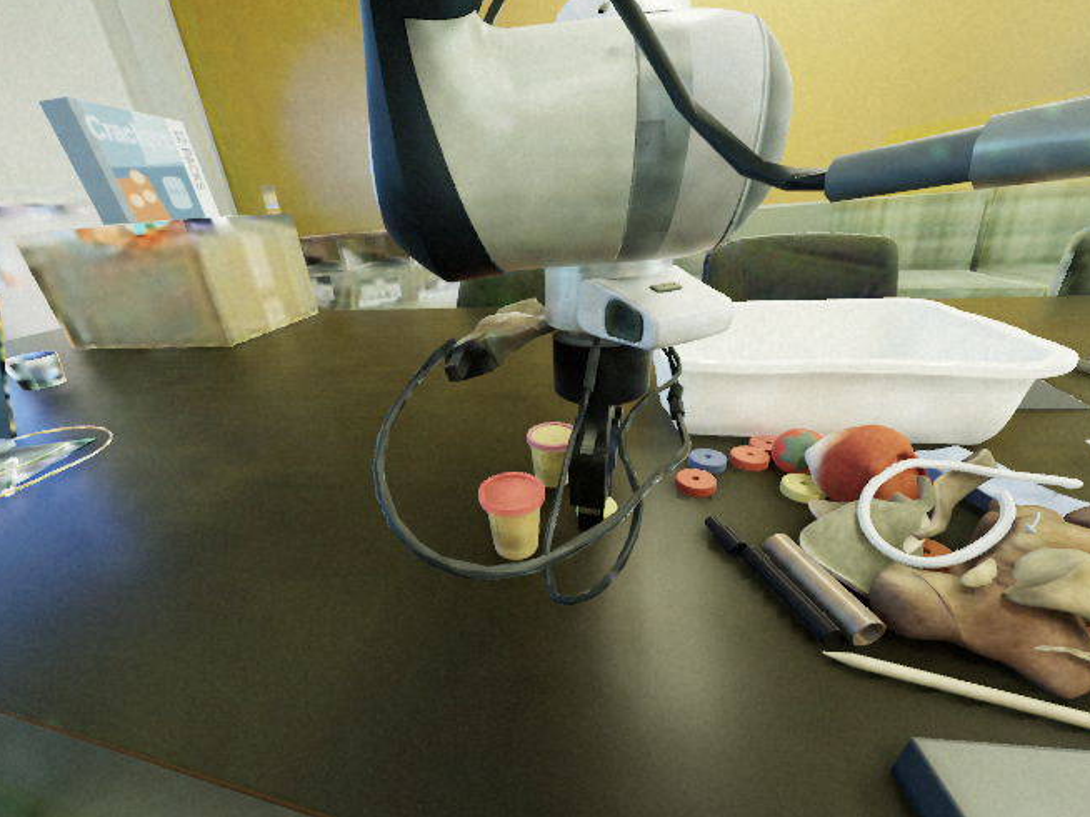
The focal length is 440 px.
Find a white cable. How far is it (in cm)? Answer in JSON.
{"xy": [990, 539], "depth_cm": 28.8}
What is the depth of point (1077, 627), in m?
0.247
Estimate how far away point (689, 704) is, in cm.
25.7
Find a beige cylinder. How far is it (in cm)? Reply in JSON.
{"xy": [859, 616], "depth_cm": 27.6}
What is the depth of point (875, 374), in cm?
43.9
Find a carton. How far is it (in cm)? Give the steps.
Position in the image: (172, 300)
Edge pixels: (160, 220), (168, 346)
Apparent span = √((168 − 160)² + (346 − 220)²) = 126 px
Physical span ≈ 30.9 cm
Distance from the camera = focal length × physical span / apparent span = 440 × 30.9 / 126 = 107.9 cm
